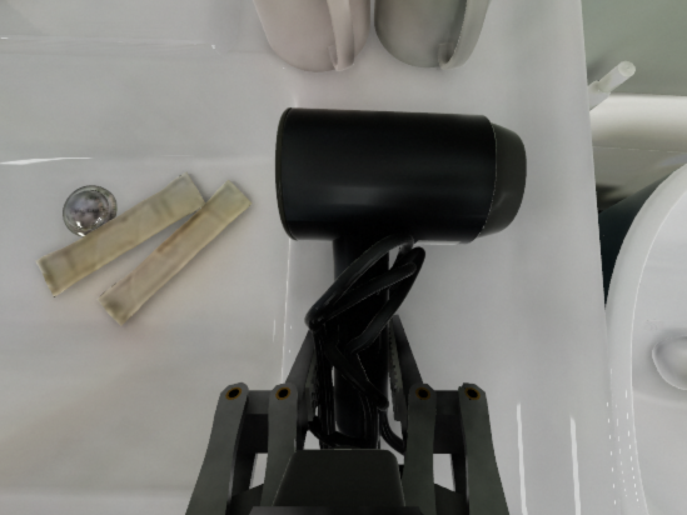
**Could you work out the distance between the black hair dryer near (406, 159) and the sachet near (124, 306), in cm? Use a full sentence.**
The black hair dryer near (406, 159) and the sachet near (124, 306) sit about 37.4 centimetres from each other.

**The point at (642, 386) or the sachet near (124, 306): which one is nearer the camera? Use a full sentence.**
For the point at (642, 386) versus the sachet near (124, 306), closer to the camera is the sachet near (124, 306).

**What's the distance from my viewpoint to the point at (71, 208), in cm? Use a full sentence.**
From the look of it, the point at (71, 208) is 35.0 centimetres from the camera.

